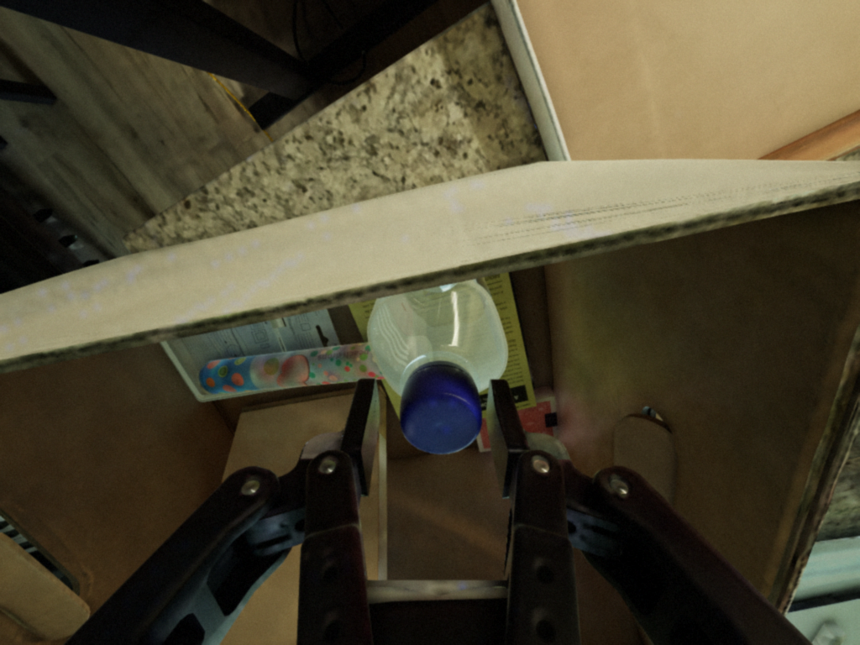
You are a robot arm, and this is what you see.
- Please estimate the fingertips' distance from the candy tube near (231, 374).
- Approx. 252 millimetres
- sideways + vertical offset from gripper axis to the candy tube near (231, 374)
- Left 182 millimetres; down 95 millimetres
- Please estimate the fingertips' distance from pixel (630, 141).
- Approx. 270 millimetres
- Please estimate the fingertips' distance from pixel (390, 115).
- Approx. 233 millimetres
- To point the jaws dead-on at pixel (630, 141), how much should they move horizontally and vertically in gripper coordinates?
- Right 159 millimetres; up 94 millimetres
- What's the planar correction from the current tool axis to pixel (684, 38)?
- Right 181 millimetres; up 159 millimetres
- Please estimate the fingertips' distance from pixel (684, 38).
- Approx. 311 millimetres
